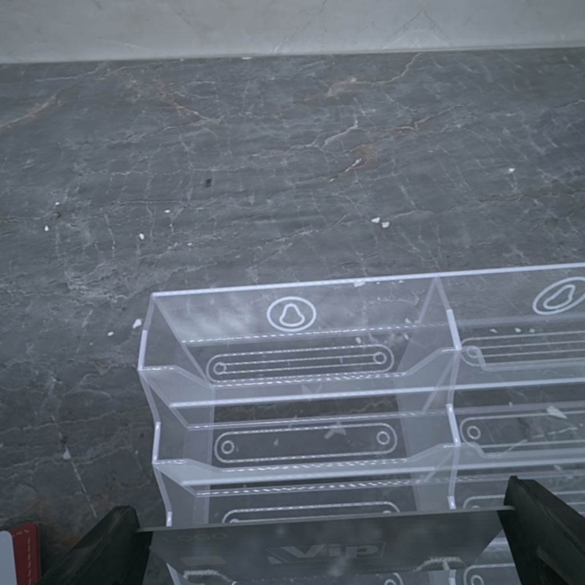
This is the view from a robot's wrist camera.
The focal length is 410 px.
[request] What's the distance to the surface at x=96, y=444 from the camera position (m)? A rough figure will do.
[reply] approximately 0.21 meters
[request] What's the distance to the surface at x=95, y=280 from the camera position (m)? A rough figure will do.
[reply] approximately 0.27 meters
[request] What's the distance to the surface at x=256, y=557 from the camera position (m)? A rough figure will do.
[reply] approximately 0.11 meters
